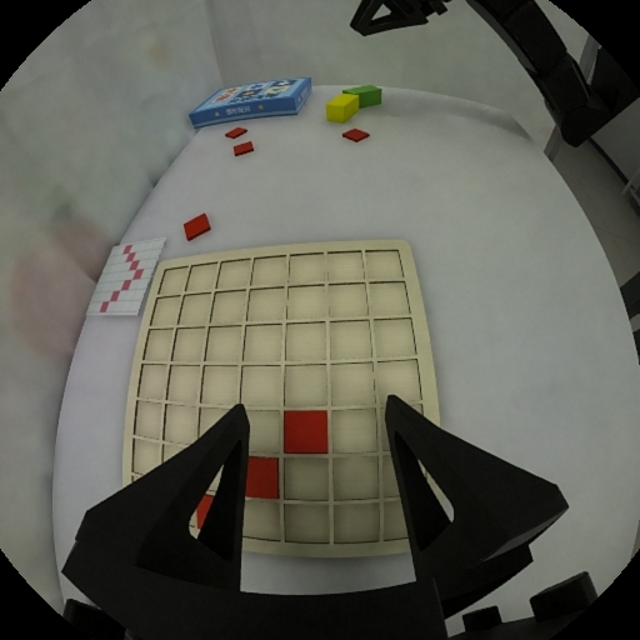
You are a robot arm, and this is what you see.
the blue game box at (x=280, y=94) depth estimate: 0.323 m.
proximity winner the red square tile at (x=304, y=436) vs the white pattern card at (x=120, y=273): The red square tile.
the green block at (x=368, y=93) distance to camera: 0.317 m.
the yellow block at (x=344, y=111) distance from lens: 0.297 m.
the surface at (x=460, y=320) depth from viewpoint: 0.181 m.
